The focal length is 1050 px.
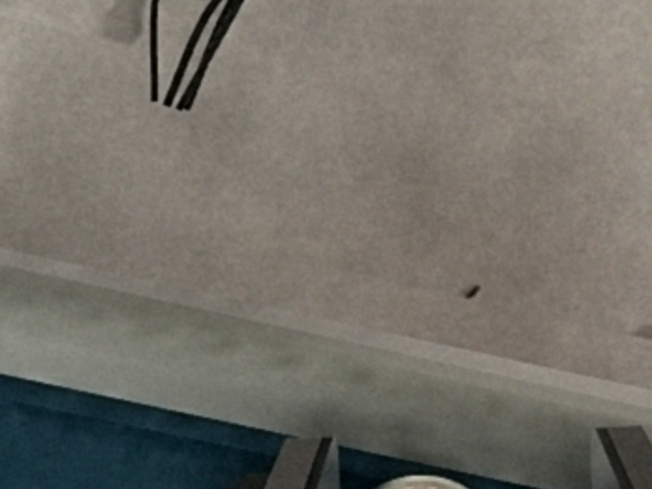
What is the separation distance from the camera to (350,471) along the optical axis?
161 millimetres

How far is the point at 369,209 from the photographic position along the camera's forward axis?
0.912 metres

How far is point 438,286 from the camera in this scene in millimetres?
919

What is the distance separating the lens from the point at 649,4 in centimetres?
85.3

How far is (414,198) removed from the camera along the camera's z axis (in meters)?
0.906

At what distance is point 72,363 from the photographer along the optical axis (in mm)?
166

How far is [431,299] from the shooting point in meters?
0.922

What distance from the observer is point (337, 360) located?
6.58 inches

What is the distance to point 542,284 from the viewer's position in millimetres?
909
